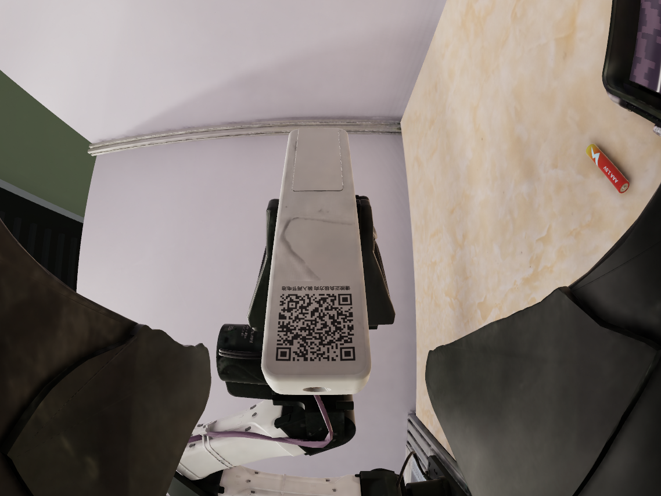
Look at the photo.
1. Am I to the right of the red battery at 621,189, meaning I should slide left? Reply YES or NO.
NO
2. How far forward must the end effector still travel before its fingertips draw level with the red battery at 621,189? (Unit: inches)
2.8 in
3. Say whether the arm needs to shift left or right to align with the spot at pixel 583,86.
Right
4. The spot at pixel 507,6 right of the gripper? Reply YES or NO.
YES
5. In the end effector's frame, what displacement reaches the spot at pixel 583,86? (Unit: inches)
Right: 7.8 in; up: 4.7 in; forward: 4.8 in
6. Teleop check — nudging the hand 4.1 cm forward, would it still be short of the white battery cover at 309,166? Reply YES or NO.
YES
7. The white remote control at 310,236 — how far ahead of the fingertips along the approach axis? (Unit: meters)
0.050 m
